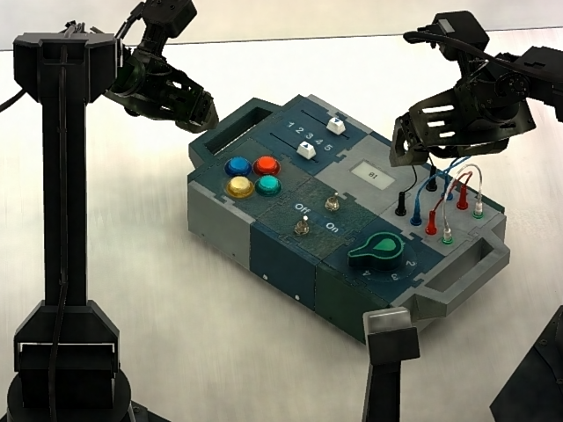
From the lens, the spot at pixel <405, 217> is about 2.58m away.
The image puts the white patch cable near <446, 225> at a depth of 2.53m.
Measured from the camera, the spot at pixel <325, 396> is 2.50m away.
